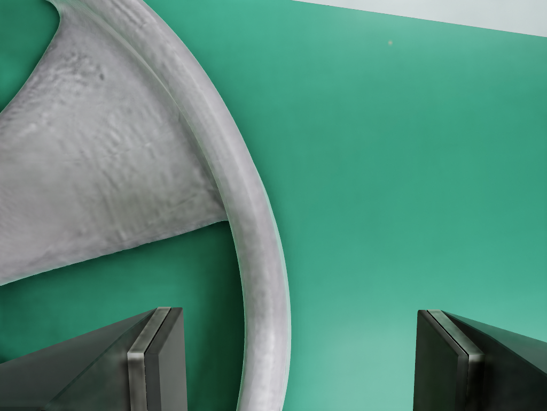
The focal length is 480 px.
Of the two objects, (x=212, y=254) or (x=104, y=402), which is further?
(x=212, y=254)

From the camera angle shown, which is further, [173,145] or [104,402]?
[173,145]

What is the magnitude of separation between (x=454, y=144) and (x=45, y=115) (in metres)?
0.15

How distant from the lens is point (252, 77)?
0.613 ft

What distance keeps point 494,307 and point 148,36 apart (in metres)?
0.15

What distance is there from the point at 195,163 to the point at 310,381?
0.295 ft

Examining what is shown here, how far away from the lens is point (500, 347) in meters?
0.07

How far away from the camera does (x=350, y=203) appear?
18.3cm

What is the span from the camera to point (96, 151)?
0.18 metres

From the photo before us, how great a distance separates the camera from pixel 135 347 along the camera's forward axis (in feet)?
0.24

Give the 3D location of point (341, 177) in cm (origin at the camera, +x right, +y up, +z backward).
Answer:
(2.6, 1.1, -18.3)

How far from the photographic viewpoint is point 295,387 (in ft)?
0.58

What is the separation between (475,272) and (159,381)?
0.14m

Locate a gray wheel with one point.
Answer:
(169, 152)

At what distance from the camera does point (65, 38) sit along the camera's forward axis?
0.590 feet

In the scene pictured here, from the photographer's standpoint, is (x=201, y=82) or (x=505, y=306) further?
(x=505, y=306)

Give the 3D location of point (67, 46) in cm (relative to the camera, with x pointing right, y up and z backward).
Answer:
(-7.7, 5.9, -18.0)

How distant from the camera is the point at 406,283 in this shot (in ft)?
0.59
